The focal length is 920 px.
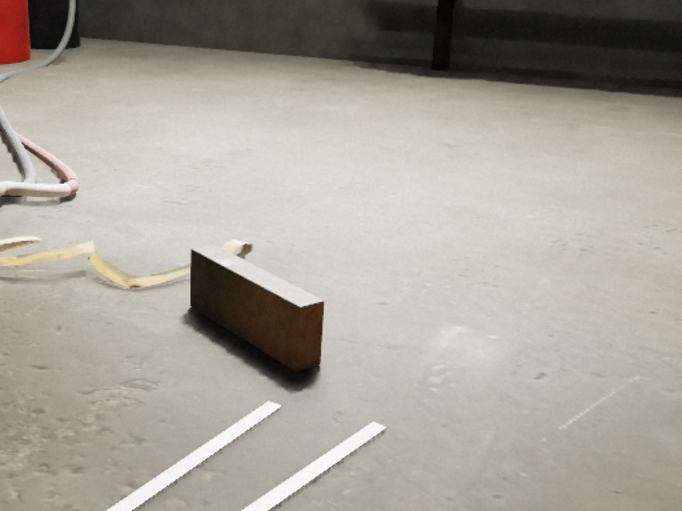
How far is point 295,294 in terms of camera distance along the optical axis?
87.2cm

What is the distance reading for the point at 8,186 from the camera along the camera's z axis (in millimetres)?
1314

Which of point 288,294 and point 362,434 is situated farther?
point 288,294

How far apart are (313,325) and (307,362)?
38mm

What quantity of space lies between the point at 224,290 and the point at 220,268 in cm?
2.4

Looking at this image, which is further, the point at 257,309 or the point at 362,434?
the point at 257,309

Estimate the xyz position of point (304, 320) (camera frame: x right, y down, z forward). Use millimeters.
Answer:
(-34, 61, 853)

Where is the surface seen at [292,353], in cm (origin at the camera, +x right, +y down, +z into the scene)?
(-4.6, 9.3, 86.6)

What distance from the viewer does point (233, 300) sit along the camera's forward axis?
92.9 cm

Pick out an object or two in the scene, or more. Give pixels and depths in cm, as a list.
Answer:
- straight strip (255, 418): 77.4 cm

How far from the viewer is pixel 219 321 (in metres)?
0.96

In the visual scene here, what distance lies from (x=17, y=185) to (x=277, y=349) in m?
0.63

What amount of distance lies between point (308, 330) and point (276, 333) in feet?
0.12

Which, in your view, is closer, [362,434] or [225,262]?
[362,434]

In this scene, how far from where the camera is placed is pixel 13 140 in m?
1.61

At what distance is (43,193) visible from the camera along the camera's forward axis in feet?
4.35

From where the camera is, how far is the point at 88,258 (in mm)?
1075

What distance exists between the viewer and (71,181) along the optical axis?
1.37 meters
